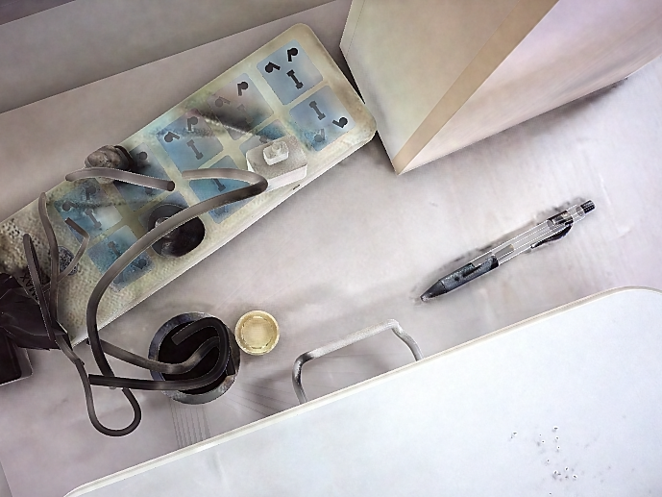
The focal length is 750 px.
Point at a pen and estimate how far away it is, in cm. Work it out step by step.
Pixel: (487, 264)
Opposite edges: (420, 295), (594, 208)
Size in pixels = √((594 - 420)² + (295 - 208)²) = 195 px
Actual size ≈ 14.2 cm
Distance = focal length × actual size / size in pixels = 750 × 14.2 / 195 = 54.6 cm
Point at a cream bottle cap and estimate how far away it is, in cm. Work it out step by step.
Pixel: (254, 329)
Opposite edges: (235, 332), (279, 332)
Size in pixels = 279 - 235 = 44 px
Actual size ≈ 3.2 cm
Distance = focal length × actual size / size in pixels = 750 × 3.2 / 44 = 54.5 cm
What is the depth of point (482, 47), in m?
0.319
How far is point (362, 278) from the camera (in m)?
0.537
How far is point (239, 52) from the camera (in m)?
0.543
